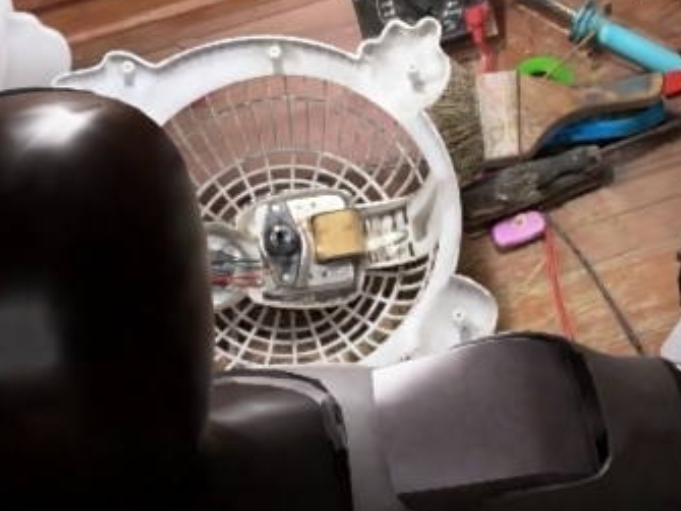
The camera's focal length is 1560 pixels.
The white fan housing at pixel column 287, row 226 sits 104 cm from the camera.
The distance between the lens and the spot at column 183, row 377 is 44 cm.
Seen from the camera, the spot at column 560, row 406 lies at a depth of 61 cm.
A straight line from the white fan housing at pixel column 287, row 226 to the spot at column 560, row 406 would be 45 cm long.
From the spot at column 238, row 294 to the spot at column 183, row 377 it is 61 cm.
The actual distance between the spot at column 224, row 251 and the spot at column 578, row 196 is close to 25 cm.
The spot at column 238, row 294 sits 105 cm from the camera.
